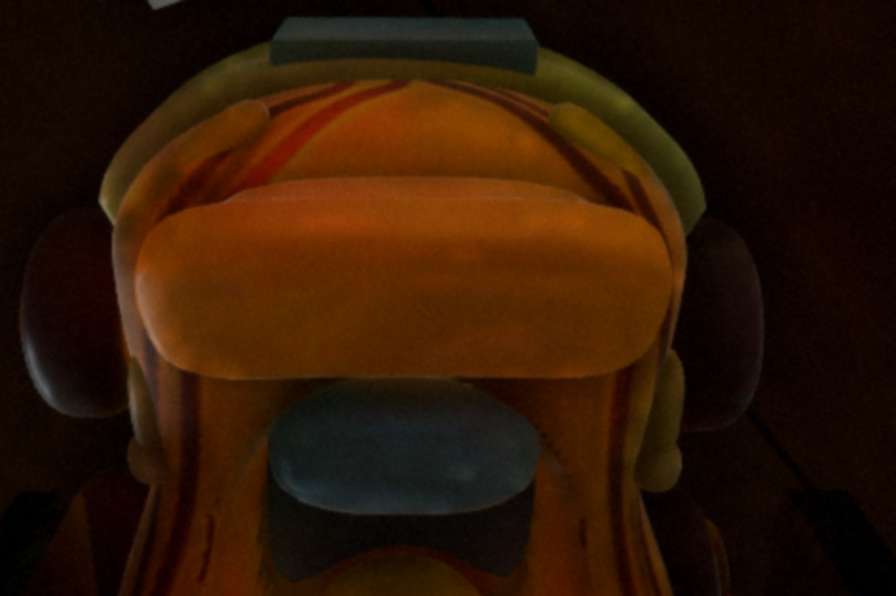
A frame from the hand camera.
**Should the TCP slide left or right to align with pixel (27, 435)?**
left

**From the fingertips, how far forward (along the gripper axis) is pixel (27, 435) (centimetres)?**
3.0 cm

**What's the fingertip-to-target distance if the target is pixel (545, 16) (centimetres)?**
6.9 cm

